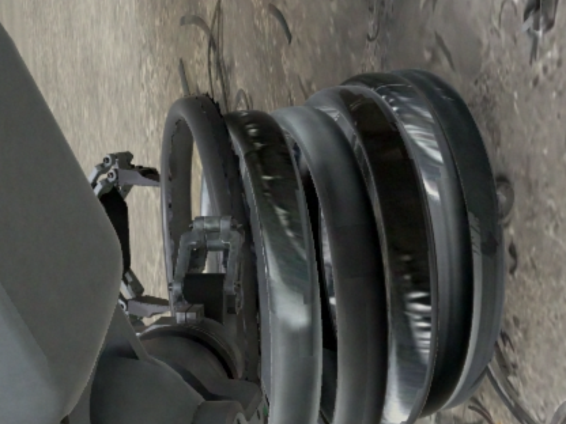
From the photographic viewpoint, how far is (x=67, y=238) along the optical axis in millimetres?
521

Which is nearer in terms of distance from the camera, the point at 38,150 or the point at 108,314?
the point at 38,150

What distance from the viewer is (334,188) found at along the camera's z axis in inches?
33.49

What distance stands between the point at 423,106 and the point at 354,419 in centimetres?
22.1

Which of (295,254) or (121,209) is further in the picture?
(121,209)

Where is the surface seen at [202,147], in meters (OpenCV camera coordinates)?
(-0.055, -0.044, 0.905)

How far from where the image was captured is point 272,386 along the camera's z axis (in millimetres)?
867

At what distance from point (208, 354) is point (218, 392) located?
51 mm

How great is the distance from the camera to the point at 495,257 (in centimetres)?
89.6

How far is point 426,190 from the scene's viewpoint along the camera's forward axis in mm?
871

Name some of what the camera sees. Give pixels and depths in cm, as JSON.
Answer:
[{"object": "dark grey ring", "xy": [389, 159], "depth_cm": 85.4}]

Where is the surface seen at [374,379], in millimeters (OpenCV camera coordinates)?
(59, 108, 850)

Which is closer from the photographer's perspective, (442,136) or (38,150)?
(38,150)

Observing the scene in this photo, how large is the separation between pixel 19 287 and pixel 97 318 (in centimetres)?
5.4

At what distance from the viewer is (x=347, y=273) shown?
0.835 meters

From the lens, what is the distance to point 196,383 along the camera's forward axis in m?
0.641

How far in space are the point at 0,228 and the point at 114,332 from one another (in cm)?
11.8

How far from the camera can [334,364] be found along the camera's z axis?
1.045m
